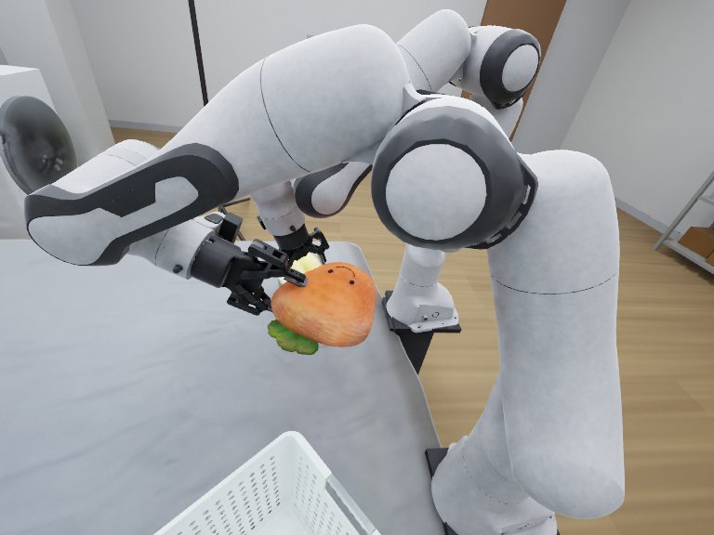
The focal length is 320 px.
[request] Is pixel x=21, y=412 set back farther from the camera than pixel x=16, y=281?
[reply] No.
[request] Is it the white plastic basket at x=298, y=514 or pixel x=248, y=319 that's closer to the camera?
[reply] Should be the white plastic basket at x=298, y=514.
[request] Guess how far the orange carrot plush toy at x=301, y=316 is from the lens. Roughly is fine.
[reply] 48 cm.
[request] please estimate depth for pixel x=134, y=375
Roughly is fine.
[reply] Maybe 72 cm.
